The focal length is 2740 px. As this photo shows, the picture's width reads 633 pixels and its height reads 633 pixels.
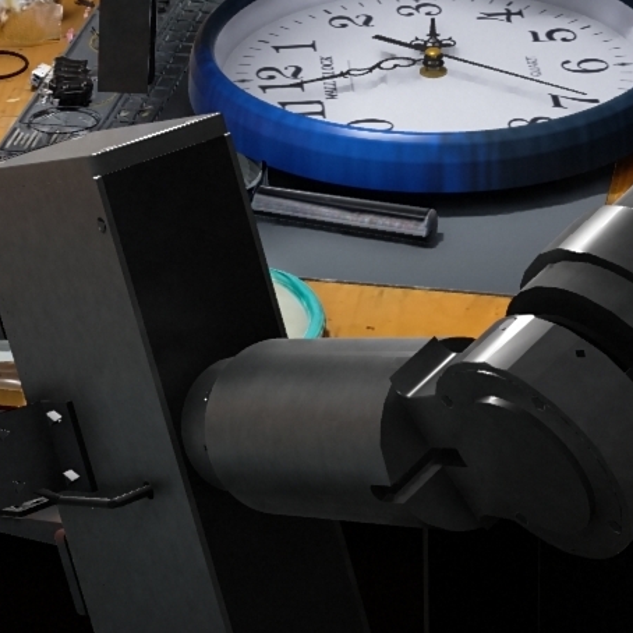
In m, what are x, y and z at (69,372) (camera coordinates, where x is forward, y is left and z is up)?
(0.771, 0.070, -0.016)

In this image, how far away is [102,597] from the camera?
80.0 centimetres

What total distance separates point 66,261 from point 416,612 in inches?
19.14

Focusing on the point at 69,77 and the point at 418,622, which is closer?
the point at 418,622

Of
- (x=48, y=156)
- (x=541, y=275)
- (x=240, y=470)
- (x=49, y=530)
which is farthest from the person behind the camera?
(x=49, y=530)

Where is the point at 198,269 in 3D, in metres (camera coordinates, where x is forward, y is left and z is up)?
(0.738, 0.032, 0.013)

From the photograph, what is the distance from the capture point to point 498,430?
24.29 inches

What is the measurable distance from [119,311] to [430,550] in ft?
5.016

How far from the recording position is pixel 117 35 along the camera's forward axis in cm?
127.1

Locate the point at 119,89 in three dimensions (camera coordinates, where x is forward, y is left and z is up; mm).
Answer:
(1277, 92, 106)

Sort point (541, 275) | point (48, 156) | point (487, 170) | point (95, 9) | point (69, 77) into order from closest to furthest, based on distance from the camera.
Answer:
point (541, 275)
point (48, 156)
point (487, 170)
point (69, 77)
point (95, 9)

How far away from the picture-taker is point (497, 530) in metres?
2.226

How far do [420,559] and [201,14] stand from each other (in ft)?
1.536

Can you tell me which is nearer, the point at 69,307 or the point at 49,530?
the point at 69,307

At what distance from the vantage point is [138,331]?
0.729 meters

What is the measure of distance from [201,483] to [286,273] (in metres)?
0.515

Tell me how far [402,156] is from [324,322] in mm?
130

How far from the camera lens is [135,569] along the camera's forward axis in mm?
775

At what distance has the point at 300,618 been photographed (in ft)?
2.473

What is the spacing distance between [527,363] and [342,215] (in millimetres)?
705

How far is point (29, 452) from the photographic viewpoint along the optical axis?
79.0 centimetres

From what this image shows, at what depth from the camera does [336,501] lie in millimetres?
674

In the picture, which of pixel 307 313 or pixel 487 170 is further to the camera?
pixel 487 170
